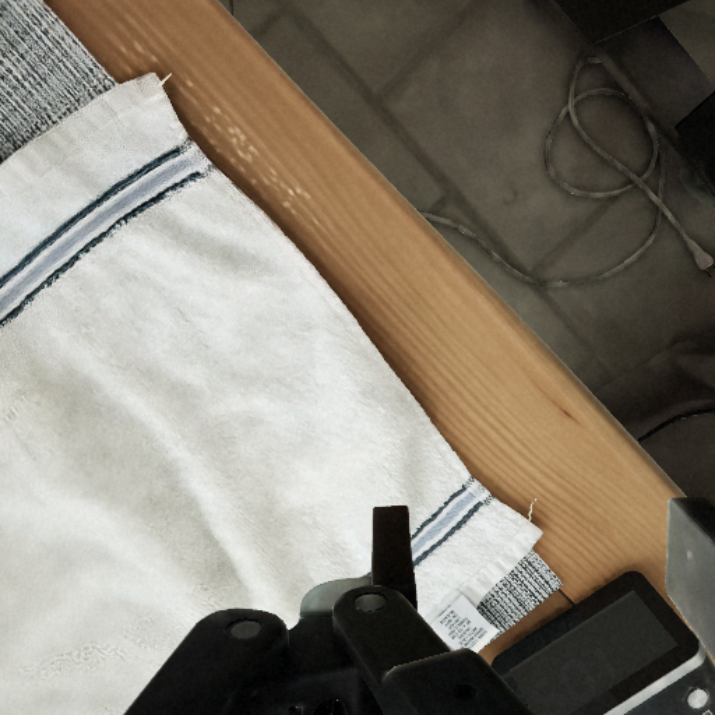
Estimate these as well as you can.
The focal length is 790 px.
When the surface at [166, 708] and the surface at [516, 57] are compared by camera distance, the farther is the surface at [516, 57].
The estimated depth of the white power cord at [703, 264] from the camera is 1045mm.
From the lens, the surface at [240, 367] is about 385mm away.
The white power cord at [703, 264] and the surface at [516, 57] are 368mm apart.
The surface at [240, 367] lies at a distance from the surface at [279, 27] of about 684mm.
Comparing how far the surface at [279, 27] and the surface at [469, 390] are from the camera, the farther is the surface at [279, 27].
